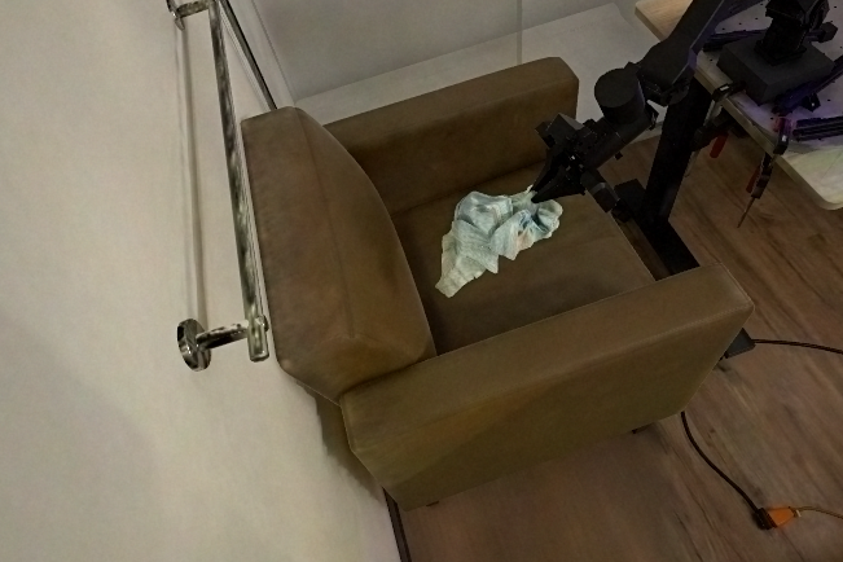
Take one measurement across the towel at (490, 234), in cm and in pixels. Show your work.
Real size ≈ 10.7 cm
Edges: (464, 196), (505, 256)
Apparent size = √((505 - 464)² + (256 - 196)²) = 73 px
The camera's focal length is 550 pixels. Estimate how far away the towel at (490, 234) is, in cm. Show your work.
Distance = focal length × real size / apparent size = 550 × 10.7 / 73 = 80.6 cm
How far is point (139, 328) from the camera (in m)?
0.426
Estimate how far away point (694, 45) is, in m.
0.767
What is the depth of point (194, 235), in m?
0.622
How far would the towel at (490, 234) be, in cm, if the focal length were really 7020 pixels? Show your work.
Distance = focal length × real size / apparent size = 7020 × 10.7 / 73 = 1029.0 cm
